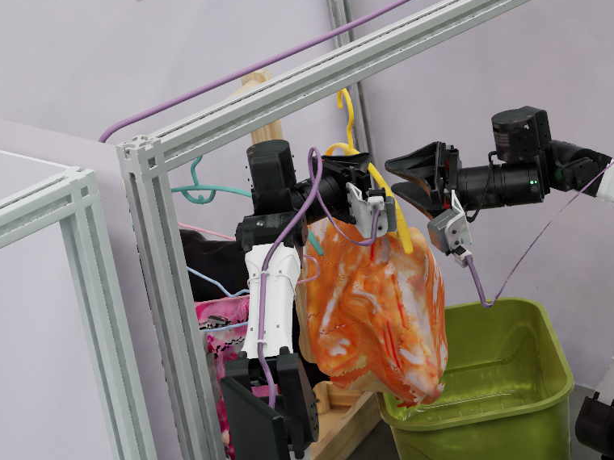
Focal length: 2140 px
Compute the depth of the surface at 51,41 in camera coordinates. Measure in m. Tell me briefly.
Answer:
The surface at 51,41 sits about 3.18 metres away.
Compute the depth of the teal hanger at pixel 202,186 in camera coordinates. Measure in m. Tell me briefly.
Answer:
The teal hanger at pixel 202,186 sits about 3.07 metres away.
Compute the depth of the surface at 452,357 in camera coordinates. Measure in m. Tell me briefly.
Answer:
The surface at 452,357 sits about 3.36 metres away.
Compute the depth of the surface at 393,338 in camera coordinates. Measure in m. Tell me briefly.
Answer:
The surface at 393,338 sits about 2.91 metres away.
